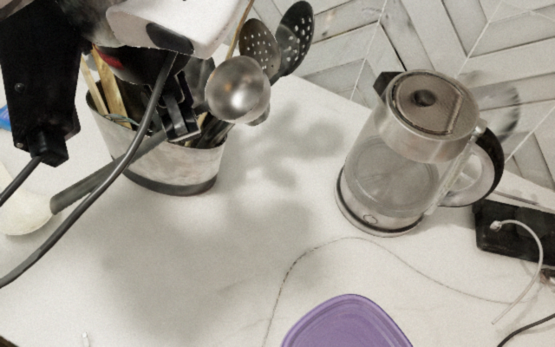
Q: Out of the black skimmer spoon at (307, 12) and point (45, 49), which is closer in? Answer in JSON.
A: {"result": "point (45, 49)"}
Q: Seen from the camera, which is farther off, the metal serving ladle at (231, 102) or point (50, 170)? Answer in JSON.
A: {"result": "point (50, 170)"}
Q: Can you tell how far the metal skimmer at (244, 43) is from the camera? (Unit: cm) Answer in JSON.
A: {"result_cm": 63.2}
